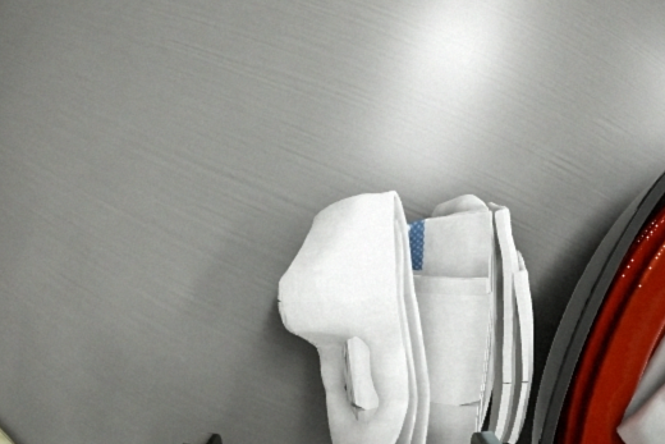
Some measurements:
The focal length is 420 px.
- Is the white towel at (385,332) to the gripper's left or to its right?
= right
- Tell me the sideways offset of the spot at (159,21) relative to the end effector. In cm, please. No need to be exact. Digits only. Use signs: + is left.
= +11
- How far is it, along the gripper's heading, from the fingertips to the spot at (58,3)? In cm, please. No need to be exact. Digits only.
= 7
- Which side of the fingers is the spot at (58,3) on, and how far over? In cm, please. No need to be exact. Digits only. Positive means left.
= +20
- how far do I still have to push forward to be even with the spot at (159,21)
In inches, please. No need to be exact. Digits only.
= 3
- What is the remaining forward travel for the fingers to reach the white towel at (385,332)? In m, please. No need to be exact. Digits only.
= 0.01
